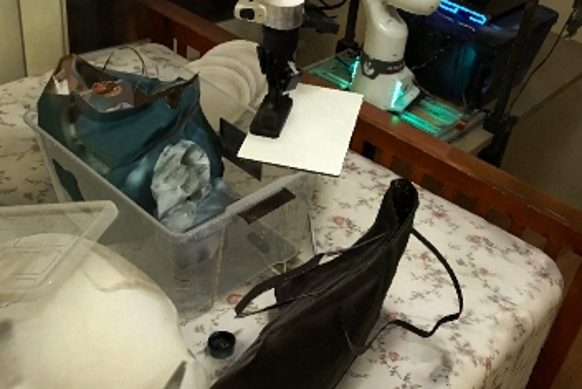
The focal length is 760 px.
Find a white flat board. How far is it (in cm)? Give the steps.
Pixel: (323, 126)
Edges: (252, 118), (352, 136)
Span in the image = sqrt((352 - 252)^2 + (136 - 118)^2) = 102 px
True span: about 20.3 cm
Distance from the camera = focal length * true span / span in the image = 760 * 20.3 / 102 = 151.3 cm
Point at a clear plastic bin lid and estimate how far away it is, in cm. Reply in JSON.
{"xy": [33, 234], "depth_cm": 138.8}
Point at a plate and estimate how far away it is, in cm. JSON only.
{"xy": [224, 63], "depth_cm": 213.8}
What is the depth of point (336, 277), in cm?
139.0
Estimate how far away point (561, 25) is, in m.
3.123
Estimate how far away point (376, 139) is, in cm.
204.2
